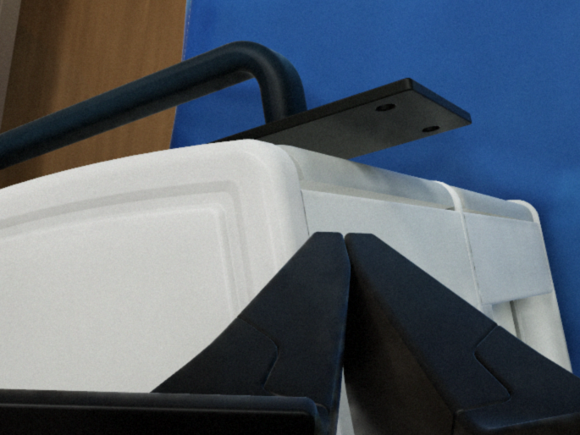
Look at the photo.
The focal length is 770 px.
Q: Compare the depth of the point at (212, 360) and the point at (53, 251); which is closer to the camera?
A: Closer: the point at (212, 360)
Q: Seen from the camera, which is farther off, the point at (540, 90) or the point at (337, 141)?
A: The point at (540, 90) is the farther one.
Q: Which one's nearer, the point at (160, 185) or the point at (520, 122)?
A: The point at (160, 185) is in front.
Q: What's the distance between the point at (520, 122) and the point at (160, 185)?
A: Best guess: 20.6 cm.
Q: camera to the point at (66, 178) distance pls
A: 16.5 cm, roughly.
